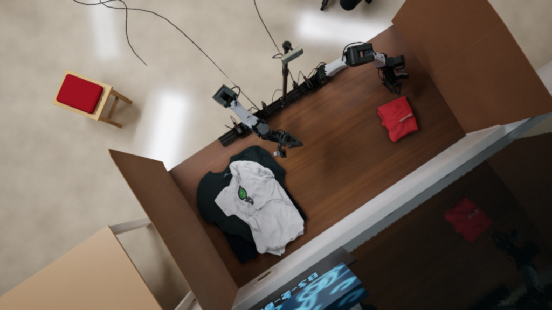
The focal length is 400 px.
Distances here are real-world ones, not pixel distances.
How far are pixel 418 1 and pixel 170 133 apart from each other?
6.477ft

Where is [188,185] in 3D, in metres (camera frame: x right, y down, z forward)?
(-0.509, 0.178, 2.366)

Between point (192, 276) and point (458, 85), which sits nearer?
point (192, 276)

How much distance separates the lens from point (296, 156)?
238.3 cm

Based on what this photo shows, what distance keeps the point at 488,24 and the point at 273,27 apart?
1.80 metres

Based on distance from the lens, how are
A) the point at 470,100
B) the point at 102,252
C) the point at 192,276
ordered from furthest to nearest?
the point at 102,252
the point at 470,100
the point at 192,276

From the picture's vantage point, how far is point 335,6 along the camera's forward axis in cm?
322.0

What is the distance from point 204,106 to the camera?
3.15 meters

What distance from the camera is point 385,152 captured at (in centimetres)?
238.8

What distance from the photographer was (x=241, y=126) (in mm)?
2368

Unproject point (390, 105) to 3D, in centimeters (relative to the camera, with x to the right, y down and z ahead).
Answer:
(66.8, -29.2, 237.1)

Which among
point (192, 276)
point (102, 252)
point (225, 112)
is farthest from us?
point (225, 112)

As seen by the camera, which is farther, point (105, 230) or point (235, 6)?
point (235, 6)

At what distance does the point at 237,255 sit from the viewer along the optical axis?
231.7 centimetres

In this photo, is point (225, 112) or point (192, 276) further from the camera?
point (225, 112)

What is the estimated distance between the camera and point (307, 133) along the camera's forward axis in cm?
239.4

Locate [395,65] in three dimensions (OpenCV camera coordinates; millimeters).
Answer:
(666, -495, 2248)

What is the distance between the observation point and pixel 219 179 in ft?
7.67

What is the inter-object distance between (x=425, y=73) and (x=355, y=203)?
88.8cm

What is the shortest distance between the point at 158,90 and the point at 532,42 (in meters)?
2.97

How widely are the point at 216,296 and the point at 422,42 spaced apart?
1.74m

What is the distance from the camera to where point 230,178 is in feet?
7.66

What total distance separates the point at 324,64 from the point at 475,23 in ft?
2.58
